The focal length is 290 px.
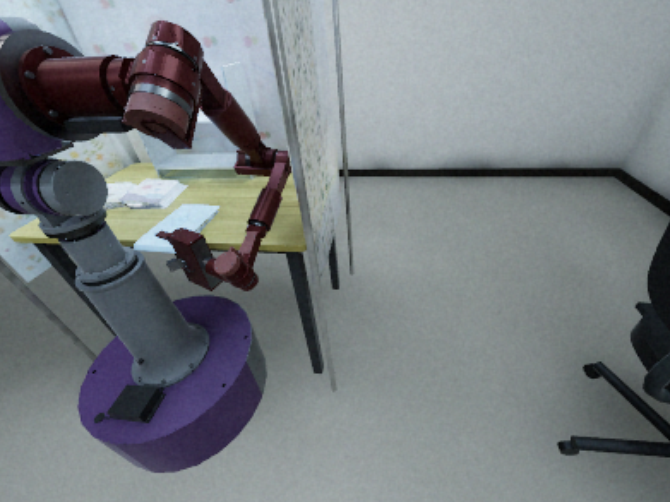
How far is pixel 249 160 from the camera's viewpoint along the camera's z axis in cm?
83.3

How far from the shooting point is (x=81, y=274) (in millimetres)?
779

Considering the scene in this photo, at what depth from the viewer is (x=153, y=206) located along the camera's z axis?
105.6 cm

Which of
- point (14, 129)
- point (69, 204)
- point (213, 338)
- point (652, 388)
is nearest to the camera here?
point (14, 129)

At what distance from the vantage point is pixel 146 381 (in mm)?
1001

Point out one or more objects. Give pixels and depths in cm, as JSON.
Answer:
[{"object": "white photo album", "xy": [161, 196], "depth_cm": 107.9}]

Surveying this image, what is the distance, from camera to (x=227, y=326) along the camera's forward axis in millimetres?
1165

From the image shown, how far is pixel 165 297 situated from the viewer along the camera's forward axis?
3.067 feet

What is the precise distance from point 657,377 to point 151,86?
1.19 meters

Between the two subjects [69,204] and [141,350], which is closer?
[69,204]

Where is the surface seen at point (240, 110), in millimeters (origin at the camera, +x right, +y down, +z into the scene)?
(-210, -317, 646)

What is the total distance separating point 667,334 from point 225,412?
133.2cm

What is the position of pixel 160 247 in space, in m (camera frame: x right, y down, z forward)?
(-0.491, -0.014, 0.843)

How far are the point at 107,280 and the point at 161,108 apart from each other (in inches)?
21.48

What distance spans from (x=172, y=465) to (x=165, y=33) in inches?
46.92

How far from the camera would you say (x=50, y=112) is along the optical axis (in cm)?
49.5

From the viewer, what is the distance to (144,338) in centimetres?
90.4

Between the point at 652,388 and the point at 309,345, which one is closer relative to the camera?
the point at 652,388
